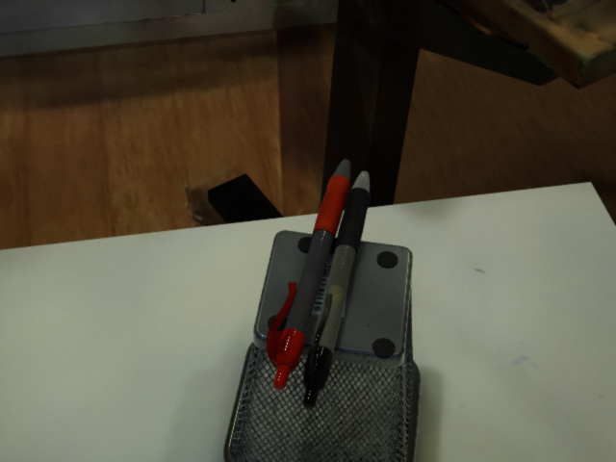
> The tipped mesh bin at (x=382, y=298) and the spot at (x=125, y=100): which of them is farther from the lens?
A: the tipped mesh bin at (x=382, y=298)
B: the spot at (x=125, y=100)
B
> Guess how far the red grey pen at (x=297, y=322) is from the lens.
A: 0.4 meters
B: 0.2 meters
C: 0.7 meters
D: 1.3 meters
A
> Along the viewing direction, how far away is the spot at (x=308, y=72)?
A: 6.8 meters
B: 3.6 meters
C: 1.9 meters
C
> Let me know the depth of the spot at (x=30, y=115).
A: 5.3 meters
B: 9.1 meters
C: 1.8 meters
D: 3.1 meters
C
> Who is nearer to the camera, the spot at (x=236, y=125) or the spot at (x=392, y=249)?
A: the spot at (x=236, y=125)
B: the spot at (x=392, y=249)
B
